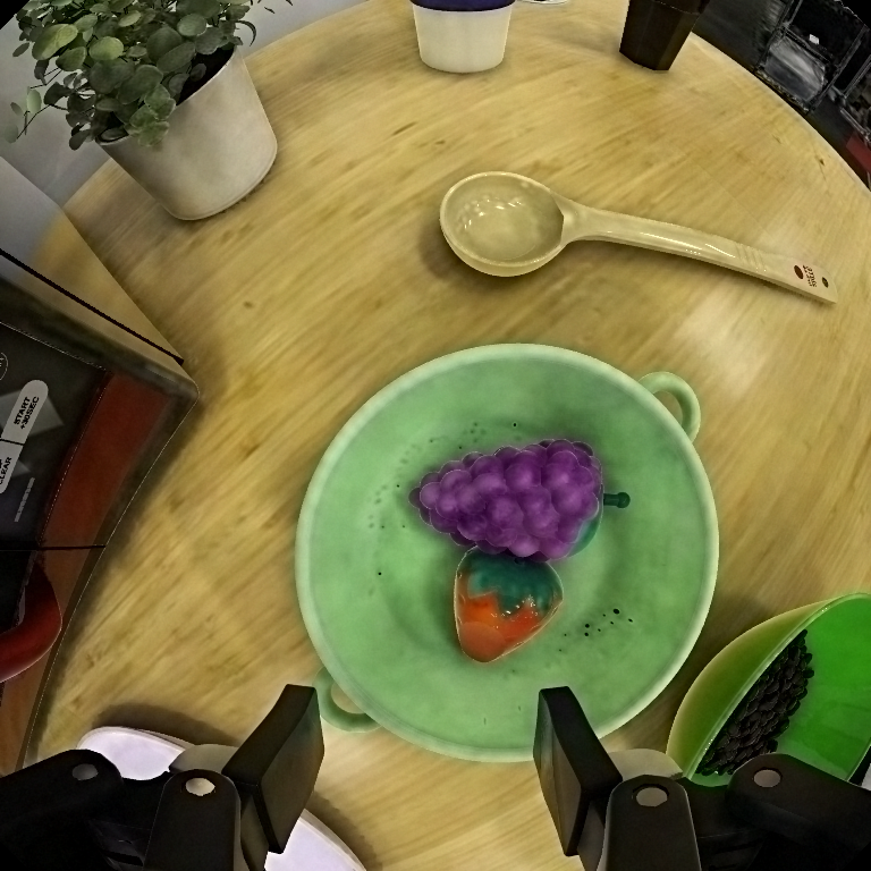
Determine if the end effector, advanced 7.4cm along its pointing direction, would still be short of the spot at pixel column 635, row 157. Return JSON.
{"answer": true}
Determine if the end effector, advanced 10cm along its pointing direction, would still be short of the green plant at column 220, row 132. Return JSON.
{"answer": false}
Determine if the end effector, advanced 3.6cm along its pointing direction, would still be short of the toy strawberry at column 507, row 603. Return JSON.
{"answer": true}
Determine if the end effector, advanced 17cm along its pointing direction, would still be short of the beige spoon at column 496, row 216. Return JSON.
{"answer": false}
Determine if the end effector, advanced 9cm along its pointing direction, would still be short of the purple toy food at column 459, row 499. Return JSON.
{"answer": false}
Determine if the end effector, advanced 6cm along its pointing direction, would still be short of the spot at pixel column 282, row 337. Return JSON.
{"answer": true}
